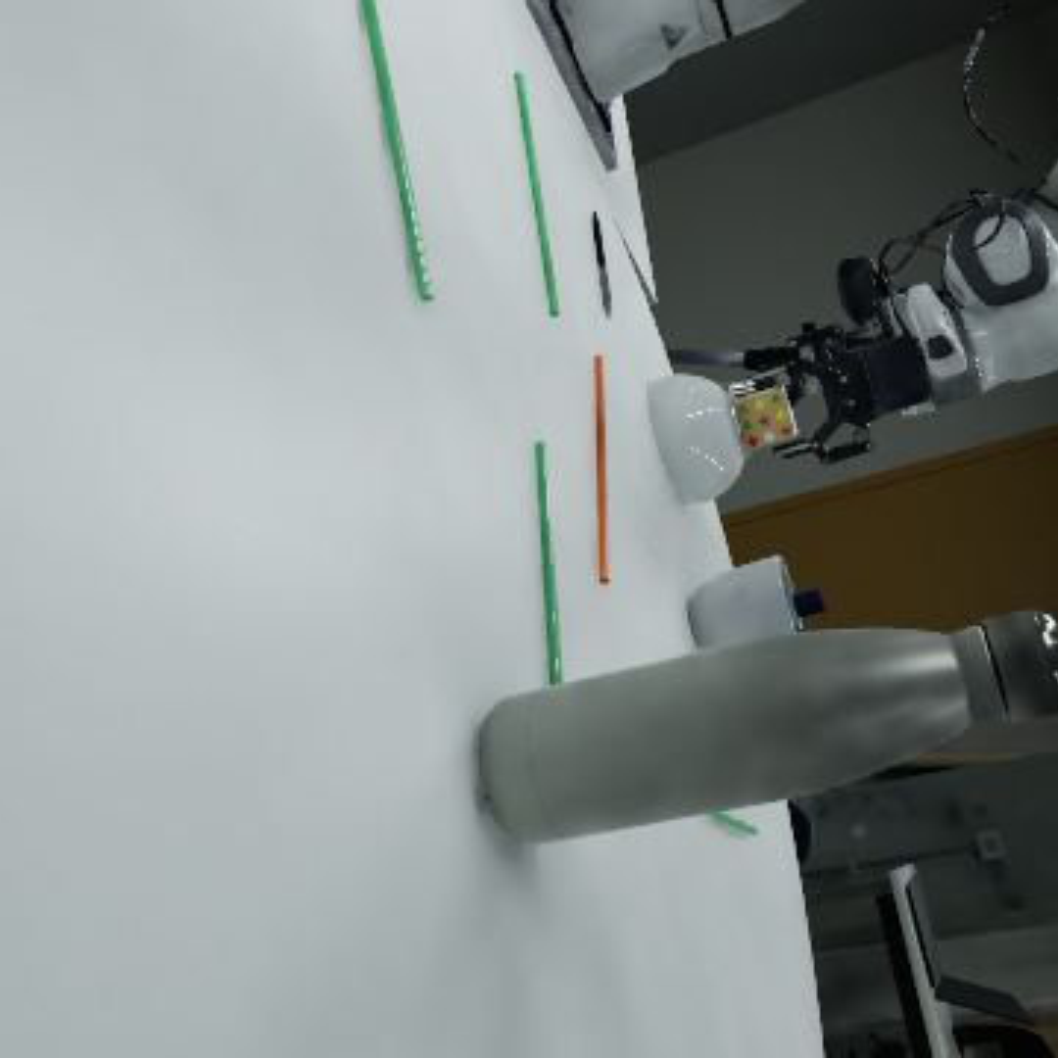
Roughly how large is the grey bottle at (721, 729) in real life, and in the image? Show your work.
True size ≈ 22.0 cm
Opposite edges: (479, 783), (992, 669)
Size in pixels = √((992 − 479)² + (783 − 669)²) = 526 px
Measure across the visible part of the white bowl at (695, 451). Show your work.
True size ≈ 13.7 cm
Opposite edges: (683, 373), (714, 496)
Size in pixels = √((714 − 683)² + (496 − 373)²) = 127 px
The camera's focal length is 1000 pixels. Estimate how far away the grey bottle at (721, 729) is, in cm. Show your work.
Depth = focal length × true size / size in pixels = 1000 × 22.0 / 526 = 41.8 cm
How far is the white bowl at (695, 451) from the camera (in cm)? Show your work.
Depth = focal length × true size / size in pixels = 1000 × 13.7 / 127 = 107.9 cm
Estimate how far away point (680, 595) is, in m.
0.96
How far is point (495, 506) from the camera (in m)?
0.56
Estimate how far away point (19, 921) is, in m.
0.22
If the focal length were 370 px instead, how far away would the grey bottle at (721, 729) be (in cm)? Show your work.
Depth = focal length × true size / size in pixels = 370 × 22.0 / 526 = 15.5 cm
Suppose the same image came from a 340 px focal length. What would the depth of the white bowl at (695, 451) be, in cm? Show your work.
Depth = focal length × true size / size in pixels = 340 × 13.7 / 127 = 36.7 cm
